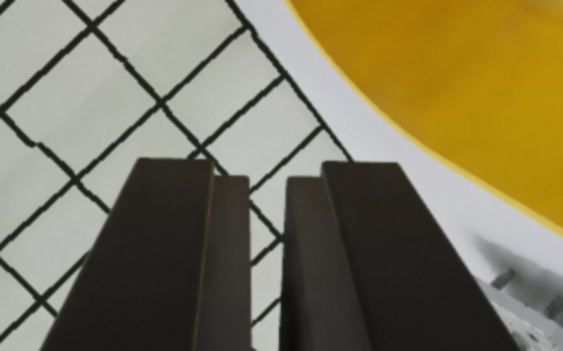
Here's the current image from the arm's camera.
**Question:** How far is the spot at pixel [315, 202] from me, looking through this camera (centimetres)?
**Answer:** Approximately 5.6 centimetres.

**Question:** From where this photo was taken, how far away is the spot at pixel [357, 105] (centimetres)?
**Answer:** Around 49.1 centimetres.

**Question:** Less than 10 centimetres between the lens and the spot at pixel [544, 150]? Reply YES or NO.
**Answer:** NO

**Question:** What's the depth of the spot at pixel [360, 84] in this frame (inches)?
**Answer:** It's about 9.4 inches away.

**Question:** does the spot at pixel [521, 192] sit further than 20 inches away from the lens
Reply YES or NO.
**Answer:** NO

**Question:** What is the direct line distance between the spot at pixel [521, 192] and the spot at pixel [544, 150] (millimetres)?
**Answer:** That's roughly 14 millimetres.

